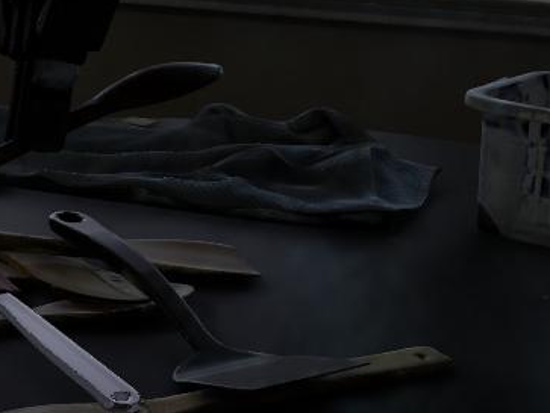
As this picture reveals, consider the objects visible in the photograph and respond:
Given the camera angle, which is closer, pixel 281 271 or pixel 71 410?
pixel 71 410

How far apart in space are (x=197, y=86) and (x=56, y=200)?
0.524 m

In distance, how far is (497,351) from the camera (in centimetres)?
84.3

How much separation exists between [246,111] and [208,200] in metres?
0.662

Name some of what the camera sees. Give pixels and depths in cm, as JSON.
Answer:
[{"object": "white plastic basket", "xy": [538, 145], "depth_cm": 104.6}, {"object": "blue-grey cloth", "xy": [256, 156], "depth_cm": 117.8}]

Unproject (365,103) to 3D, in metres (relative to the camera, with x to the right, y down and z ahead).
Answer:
(0.118, -0.134, 1.721)

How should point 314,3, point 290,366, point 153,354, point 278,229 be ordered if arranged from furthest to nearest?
point 314,3
point 278,229
point 153,354
point 290,366

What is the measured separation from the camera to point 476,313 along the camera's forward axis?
90.8cm

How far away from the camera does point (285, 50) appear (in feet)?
5.618

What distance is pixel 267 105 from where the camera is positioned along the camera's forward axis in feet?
5.690

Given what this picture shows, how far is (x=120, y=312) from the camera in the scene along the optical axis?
0.829m

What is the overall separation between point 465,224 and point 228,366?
0.391m

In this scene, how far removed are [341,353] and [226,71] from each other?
37.31 inches

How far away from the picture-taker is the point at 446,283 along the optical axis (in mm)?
965

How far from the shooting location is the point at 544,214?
45.51 inches

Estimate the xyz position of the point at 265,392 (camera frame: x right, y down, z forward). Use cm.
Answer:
(-0.5, 10.3, 74.0)

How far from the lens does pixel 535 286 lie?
38.25 inches

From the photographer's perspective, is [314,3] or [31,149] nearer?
[31,149]
